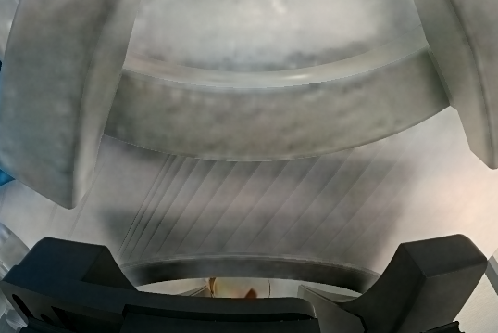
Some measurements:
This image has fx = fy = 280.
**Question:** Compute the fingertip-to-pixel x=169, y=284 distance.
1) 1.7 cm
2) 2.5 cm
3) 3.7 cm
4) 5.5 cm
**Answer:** 4) 5.5 cm

